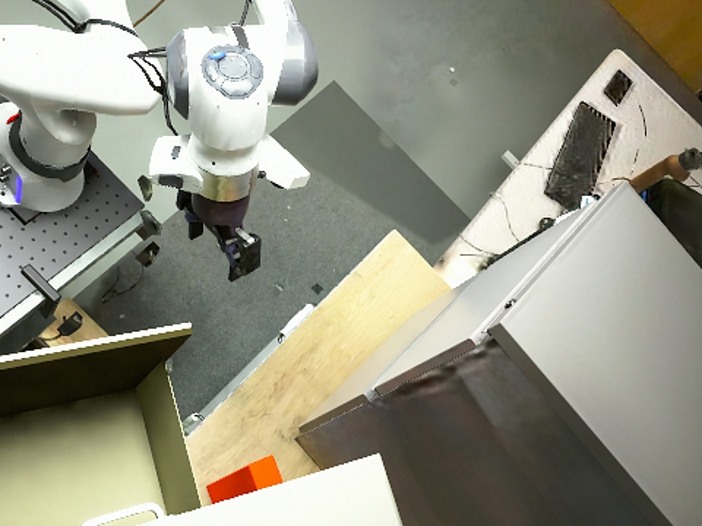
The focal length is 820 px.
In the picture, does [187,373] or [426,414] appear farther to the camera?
[187,373]

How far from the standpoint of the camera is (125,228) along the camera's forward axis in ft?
5.035

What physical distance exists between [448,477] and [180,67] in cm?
75.4

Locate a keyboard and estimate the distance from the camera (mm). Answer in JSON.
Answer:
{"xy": [585, 126], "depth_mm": 2594}

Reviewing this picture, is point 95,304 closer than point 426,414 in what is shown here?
No

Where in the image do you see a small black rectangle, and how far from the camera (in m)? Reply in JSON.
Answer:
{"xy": [614, 89], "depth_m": 2.741}

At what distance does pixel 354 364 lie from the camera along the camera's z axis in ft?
5.569

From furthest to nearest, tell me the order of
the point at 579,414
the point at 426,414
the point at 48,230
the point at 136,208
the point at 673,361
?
the point at 136,208 → the point at 48,230 → the point at 426,414 → the point at 673,361 → the point at 579,414

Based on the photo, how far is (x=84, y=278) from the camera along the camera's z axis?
2422 mm

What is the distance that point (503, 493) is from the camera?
1.221 metres

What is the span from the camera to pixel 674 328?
1166mm

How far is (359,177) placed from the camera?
3.051 m

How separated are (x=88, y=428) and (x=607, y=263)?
0.820 m

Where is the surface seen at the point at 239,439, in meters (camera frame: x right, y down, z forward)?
(-0.209, 0.329, 1.522)

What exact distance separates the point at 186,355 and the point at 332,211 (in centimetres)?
78.7

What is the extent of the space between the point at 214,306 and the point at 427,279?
0.939 metres

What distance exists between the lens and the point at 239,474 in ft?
4.330

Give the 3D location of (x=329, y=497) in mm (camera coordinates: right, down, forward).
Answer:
(-19, 210, 731)

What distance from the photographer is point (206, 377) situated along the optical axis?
247.8cm
